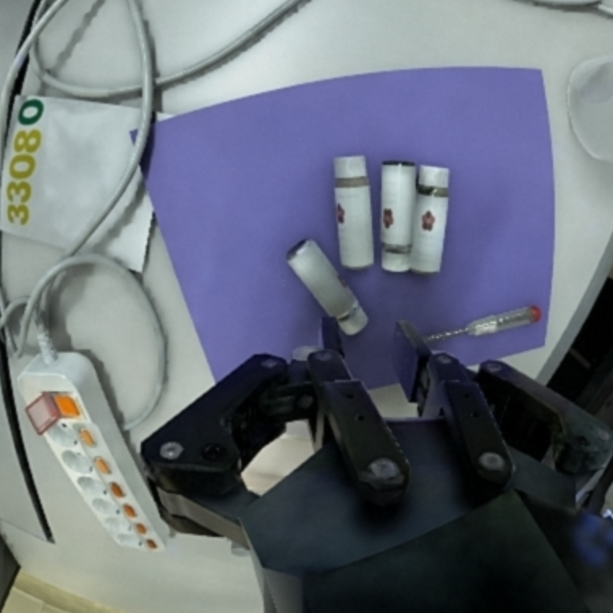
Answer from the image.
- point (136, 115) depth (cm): 21.6
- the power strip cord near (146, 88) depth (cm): 20.0
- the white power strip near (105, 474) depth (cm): 30.9
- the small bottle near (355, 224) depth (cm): 23.8
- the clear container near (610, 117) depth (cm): 17.4
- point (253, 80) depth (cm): 21.9
